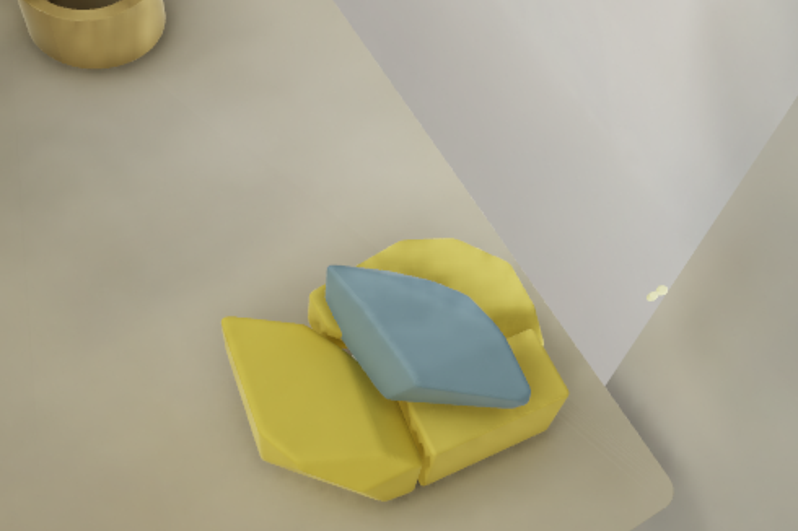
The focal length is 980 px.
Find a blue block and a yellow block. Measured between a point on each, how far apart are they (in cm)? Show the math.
Blue block: at (427, 352), depth ≈ 51.2 cm
Yellow block: at (300, 419), depth ≈ 54.1 cm
Gap in the image plane ≈ 8.2 cm
Depth gap = 54.1 - 51.2 = 2.9 cm
Total distance = √(gap in the image plane² + depth gap²) = √(8.2² + 2.9²) = 8.7 cm
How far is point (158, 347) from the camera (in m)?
0.615
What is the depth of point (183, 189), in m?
0.670
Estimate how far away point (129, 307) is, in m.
0.624
